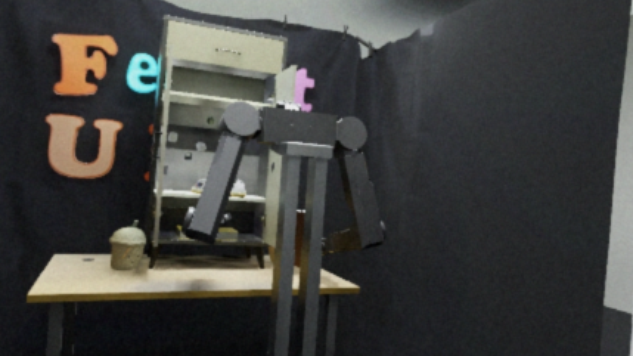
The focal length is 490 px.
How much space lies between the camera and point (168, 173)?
236.1cm

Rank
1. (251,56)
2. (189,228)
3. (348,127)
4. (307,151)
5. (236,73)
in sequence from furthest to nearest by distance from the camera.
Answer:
1. (236,73)
2. (251,56)
3. (348,127)
4. (307,151)
5. (189,228)

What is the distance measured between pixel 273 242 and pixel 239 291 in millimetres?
320

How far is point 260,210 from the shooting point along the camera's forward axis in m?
2.405

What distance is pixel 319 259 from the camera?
5.193 ft

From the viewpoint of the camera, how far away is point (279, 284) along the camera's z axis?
1534mm

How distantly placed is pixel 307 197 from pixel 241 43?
2.975 feet

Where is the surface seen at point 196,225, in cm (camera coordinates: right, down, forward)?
(-35.2, 13.9, 143.5)

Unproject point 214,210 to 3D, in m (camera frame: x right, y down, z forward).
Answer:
(-0.306, 0.097, 1.465)

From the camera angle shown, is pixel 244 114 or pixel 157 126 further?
pixel 157 126

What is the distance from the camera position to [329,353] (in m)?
2.010

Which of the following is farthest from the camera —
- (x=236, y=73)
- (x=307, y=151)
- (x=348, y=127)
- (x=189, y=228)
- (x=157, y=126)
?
(x=236, y=73)

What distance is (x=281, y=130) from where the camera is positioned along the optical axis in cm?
162.0

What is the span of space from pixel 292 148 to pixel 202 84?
1.063 meters

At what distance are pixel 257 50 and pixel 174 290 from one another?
1098mm

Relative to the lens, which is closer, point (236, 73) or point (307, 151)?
point (307, 151)

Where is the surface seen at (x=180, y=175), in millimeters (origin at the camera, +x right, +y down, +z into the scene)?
(-663, -15, 2381)

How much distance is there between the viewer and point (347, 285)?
6.589ft

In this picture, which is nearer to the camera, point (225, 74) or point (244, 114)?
point (244, 114)

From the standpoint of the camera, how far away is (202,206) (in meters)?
1.458

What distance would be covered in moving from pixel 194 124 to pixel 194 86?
187 mm

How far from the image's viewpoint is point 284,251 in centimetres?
153.7

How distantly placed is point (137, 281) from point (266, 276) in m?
0.518
